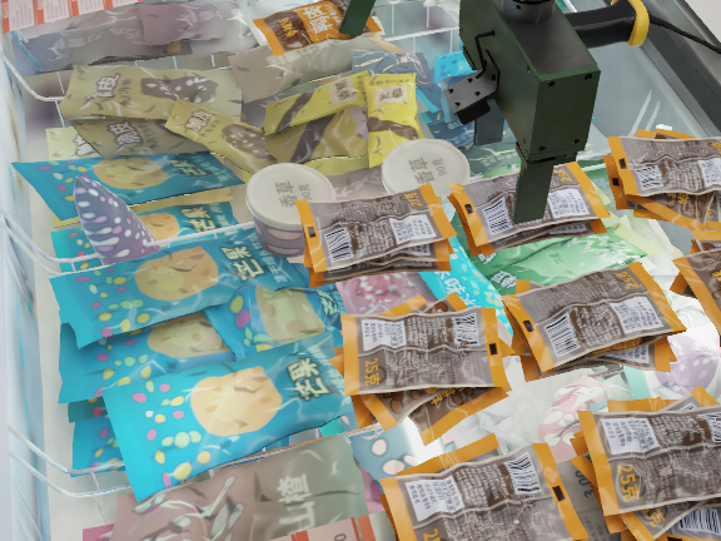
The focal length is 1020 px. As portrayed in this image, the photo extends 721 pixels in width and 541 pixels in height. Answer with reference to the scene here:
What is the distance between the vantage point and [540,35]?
687mm

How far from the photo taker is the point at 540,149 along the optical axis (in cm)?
70.2

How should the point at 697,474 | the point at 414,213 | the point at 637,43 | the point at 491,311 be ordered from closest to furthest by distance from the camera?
1. the point at 697,474
2. the point at 491,311
3. the point at 414,213
4. the point at 637,43

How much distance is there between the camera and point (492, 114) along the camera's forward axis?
833mm

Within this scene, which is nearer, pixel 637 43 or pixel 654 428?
pixel 654 428

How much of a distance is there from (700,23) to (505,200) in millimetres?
388

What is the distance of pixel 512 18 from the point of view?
697 millimetres

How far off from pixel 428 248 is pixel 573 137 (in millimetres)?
165

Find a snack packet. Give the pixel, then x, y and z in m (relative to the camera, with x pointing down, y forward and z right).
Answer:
(676, 160), at (-0.093, 0.870, 0.269)

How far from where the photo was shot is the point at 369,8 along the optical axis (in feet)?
3.317

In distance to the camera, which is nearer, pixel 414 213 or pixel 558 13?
pixel 558 13

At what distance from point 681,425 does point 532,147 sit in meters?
0.211

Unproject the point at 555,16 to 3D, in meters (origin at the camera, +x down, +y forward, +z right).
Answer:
(-0.174, 0.700, 0.134)

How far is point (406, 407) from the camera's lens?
718mm

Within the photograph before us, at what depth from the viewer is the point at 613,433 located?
2.210 ft

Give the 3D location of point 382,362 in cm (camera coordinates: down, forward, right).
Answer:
(6.6, 72.7, 1.6)

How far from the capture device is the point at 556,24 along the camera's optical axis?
69.5cm

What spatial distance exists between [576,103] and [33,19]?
0.674m
